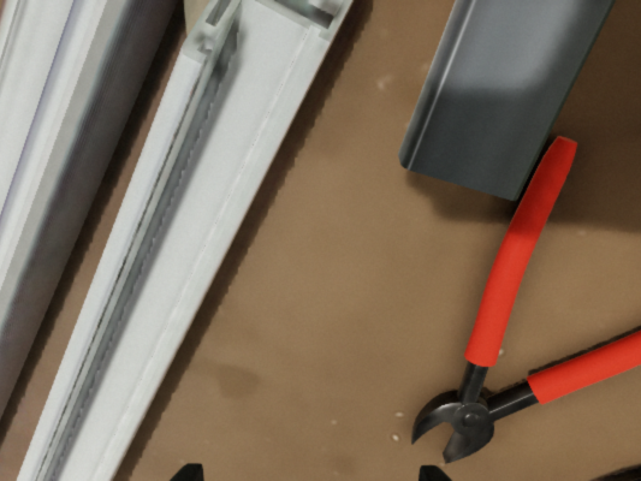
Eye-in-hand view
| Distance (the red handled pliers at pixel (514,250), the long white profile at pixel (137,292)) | 13.8 cm. |
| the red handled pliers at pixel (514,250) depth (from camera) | 20.8 cm. |
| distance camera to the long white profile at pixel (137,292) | 20.5 cm. |
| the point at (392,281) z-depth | 23.0 cm. |
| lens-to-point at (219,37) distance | 15.5 cm. |
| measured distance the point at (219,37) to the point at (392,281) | 11.9 cm. |
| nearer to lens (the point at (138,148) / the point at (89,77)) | The point at (89,77). |
